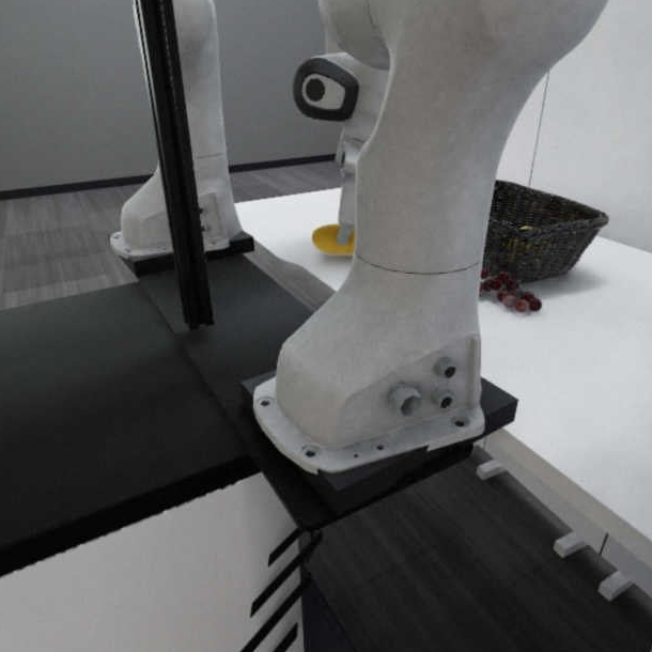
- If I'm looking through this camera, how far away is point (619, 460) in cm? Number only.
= 47.7
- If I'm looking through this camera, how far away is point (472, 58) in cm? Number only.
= 29.4
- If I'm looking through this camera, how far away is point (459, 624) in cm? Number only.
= 110.2
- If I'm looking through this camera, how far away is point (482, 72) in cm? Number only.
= 30.1
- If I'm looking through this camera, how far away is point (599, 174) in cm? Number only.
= 99.9
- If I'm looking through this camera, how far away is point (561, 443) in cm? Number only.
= 49.7
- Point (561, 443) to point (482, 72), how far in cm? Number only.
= 35.1
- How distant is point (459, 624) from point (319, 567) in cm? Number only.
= 32.8
